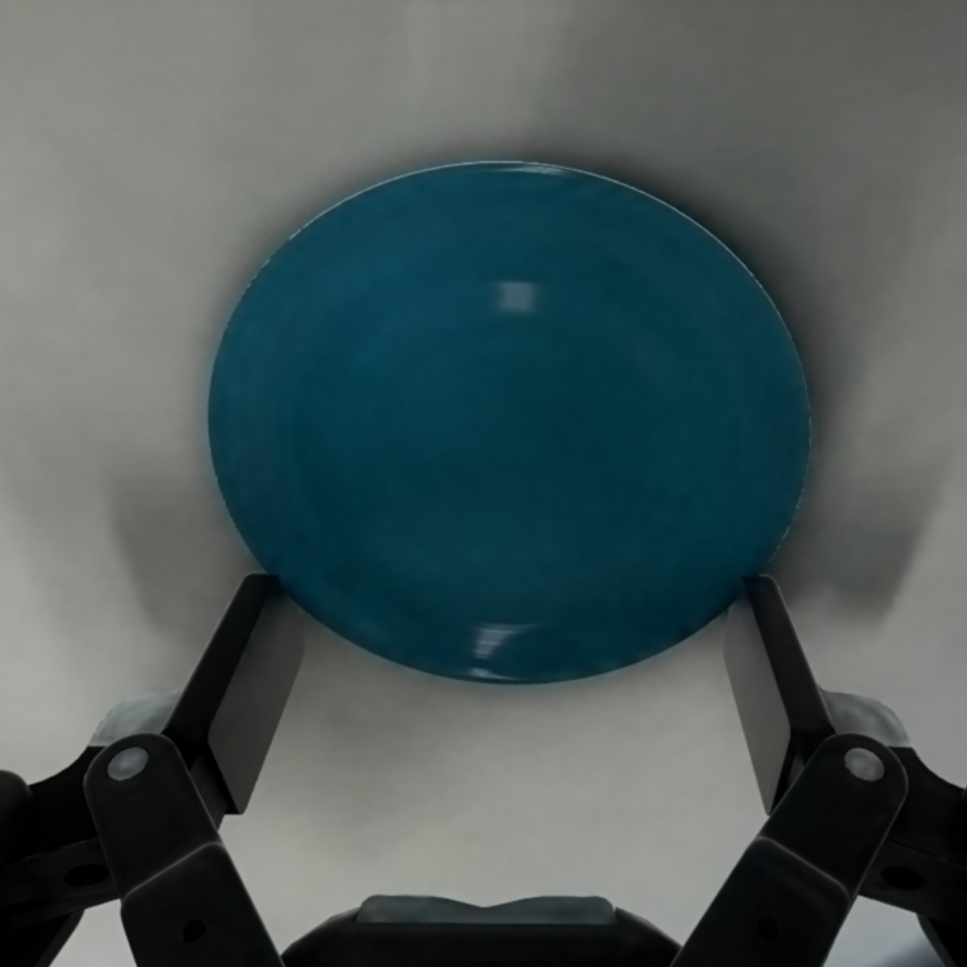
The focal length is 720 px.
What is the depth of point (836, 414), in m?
0.125
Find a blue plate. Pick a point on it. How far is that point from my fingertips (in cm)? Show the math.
Where the fingertips would meet: at (513, 564), depth ≈ 15.2 cm
Blue plate: at (580, 470), depth ≈ 12.7 cm
Forward = object depth − fingertip depth = 12.7 − 15.2 = -2.5 cm
Right of the fingertips ≈ 1.3 cm
Down from the fingertips ≈ -1.8 cm
Distance = √(forward² + right² + down²) = √((-2.5)² + 1.3² + (-1.8)²) = 3.3 cm
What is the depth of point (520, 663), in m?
0.149
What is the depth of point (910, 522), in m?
0.138
